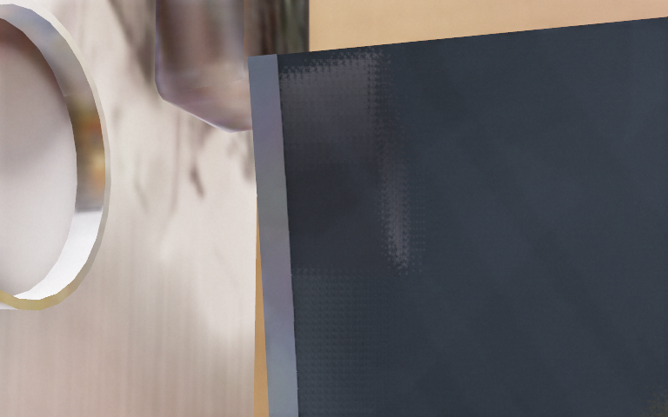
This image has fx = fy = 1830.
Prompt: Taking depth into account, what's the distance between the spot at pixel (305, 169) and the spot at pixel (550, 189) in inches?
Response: About 4.8 in.

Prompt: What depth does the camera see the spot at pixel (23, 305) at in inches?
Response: About 25.6 in.

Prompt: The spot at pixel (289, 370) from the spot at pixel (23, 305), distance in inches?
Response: About 10.4 in.

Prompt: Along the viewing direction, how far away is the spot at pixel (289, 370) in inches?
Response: About 35.3 in.

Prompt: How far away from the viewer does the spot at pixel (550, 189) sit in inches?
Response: About 33.9 in.

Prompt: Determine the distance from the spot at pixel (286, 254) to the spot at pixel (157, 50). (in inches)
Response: About 6.6 in.

